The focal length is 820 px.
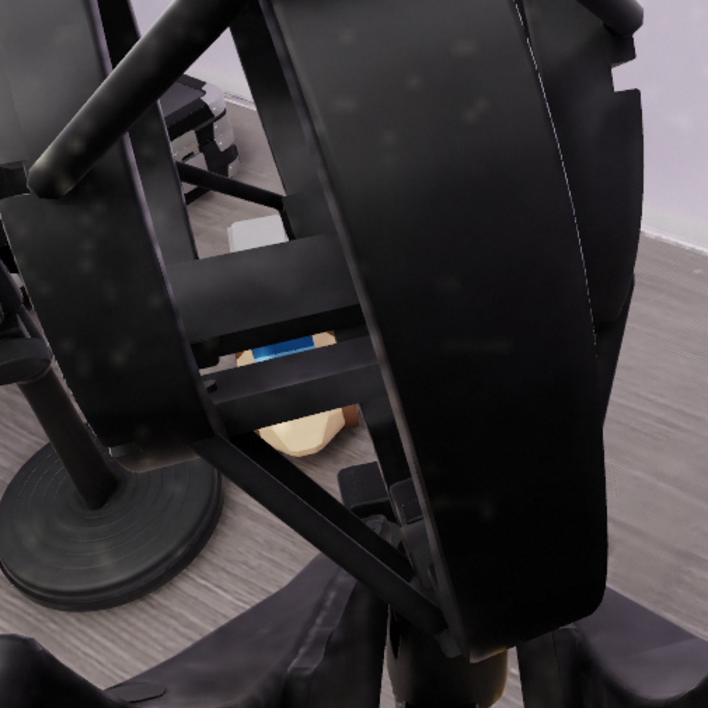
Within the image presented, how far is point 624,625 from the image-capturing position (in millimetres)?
85

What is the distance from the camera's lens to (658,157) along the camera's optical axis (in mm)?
567

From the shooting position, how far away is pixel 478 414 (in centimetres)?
3.6

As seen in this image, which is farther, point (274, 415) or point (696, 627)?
point (696, 627)

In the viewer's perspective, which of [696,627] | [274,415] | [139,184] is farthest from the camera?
[696,627]

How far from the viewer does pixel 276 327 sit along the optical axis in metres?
0.092

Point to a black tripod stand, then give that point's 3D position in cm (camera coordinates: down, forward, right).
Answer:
[410,35], at (-1.2, 3.2, 0.2)

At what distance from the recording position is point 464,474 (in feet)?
0.126

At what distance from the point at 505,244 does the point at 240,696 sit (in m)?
0.050

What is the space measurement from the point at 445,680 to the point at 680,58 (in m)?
0.493

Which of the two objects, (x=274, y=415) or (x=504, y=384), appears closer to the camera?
(x=504, y=384)

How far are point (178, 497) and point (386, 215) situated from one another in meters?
0.424

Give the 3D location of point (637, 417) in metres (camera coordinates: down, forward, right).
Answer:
(0.036, 0.459, 0.166)

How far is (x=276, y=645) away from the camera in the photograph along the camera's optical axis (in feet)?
0.279

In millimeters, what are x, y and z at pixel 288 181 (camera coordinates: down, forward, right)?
(-25, 119, -9)

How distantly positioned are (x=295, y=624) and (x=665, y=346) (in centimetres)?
45.2

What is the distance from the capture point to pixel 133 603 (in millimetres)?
423

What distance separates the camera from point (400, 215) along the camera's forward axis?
3.2 cm
